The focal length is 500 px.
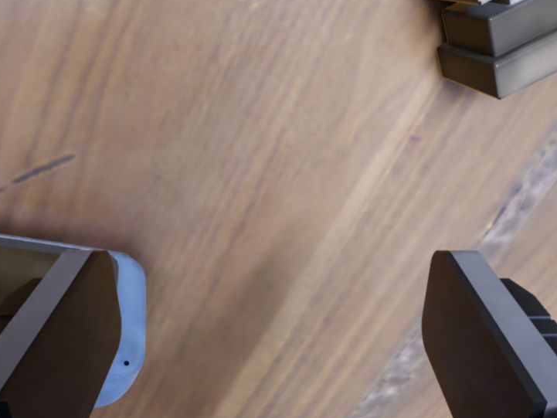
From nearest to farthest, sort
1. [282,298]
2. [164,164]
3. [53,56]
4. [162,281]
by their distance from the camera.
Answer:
[53,56] → [164,164] → [162,281] → [282,298]

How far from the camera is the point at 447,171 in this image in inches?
8.35

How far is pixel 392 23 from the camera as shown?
17.4cm

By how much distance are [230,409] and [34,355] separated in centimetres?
20.0

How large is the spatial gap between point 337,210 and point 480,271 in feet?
0.411

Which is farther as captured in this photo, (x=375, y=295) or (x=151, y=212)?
(x=375, y=295)

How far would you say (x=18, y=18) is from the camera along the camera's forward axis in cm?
14.3

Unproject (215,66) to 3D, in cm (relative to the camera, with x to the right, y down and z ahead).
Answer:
(-2.1, -4.8, 16.5)

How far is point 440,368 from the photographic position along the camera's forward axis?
0.288 feet

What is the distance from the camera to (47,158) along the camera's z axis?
16.4cm

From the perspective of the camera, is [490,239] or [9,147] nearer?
[9,147]

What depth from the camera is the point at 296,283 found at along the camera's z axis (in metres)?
0.219

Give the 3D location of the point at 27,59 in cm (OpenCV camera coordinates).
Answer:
(-7.6, -4.5, 14.9)

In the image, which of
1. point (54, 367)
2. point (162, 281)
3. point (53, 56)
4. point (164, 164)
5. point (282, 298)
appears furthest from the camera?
point (282, 298)

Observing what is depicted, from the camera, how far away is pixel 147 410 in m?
0.232

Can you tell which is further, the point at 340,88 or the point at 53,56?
the point at 340,88

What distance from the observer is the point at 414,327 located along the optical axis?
25.4cm

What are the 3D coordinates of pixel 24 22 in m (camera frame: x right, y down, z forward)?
(-0.074, -0.054, 0.144)

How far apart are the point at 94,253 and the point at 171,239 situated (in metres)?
0.106

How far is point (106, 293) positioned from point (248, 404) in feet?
0.588

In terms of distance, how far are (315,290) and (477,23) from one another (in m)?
0.126

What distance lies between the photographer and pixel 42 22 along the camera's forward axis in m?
0.145

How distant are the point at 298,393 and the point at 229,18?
0.184 metres
